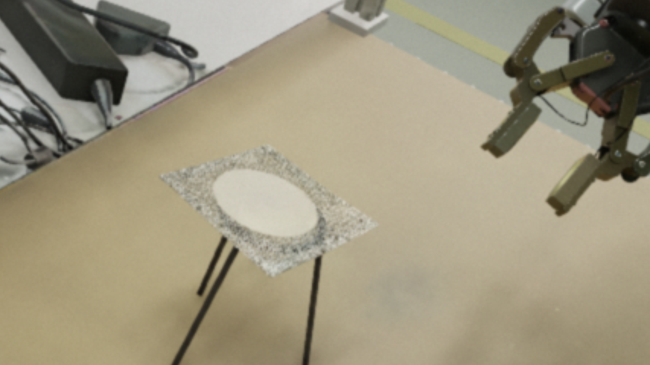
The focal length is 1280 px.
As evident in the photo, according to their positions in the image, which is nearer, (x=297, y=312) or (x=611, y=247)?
(x=297, y=312)

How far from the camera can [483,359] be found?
1.123 metres

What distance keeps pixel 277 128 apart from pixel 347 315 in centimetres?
30.5

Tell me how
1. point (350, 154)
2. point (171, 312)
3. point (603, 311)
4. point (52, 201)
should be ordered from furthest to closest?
point (350, 154) > point (603, 311) > point (52, 201) > point (171, 312)

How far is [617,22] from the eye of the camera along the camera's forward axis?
968mm

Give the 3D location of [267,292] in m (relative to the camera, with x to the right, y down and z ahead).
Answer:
(-0.050, 0.095, 1.105)

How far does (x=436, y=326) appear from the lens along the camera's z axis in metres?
1.143

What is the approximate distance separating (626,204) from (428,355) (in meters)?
0.461

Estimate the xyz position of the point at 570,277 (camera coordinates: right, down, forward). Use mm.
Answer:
(247, 96, 1289)

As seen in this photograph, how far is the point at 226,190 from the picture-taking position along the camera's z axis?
0.964 meters

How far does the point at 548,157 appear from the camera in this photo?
1.505 meters

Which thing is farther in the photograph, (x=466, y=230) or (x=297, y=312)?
(x=466, y=230)

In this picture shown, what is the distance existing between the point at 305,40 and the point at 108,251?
557 mm

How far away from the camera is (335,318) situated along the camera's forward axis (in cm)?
110.5

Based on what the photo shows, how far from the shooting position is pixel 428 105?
4.984 feet

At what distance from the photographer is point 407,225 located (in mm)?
1273

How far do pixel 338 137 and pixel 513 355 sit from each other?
349 mm
